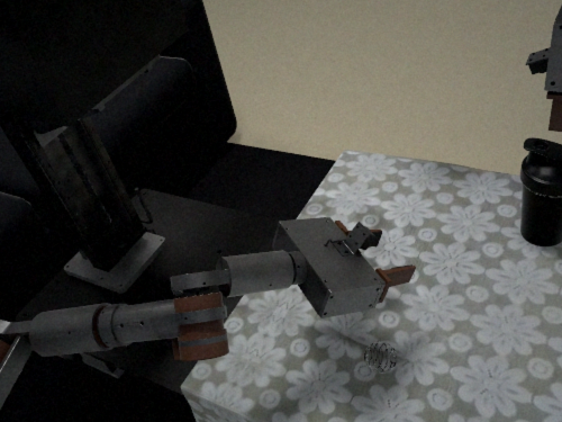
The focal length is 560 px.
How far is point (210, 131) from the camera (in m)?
2.092
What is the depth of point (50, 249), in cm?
157.8
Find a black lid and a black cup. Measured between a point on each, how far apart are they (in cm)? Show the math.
Black lid: pixel (549, 171), depth ≈ 78.7 cm
Black cup: pixel (546, 226), depth ≈ 84.3 cm
Difference in the image plane ≈ 7.9 cm
Depth difference = 84.3 - 78.7 = 5.6 cm
Total distance = √(difference in the image plane² + depth difference²) = √(7.9² + 5.6²) = 9.7 cm
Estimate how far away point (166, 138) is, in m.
1.894
